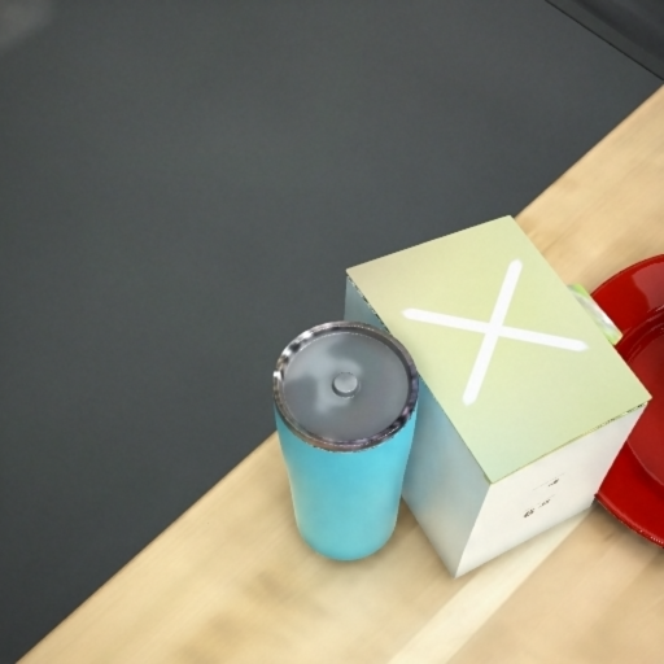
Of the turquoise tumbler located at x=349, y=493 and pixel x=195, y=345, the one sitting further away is pixel x=195, y=345.
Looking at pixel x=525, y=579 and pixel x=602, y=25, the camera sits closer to pixel x=525, y=579.
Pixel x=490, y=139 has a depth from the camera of 2.55 m.
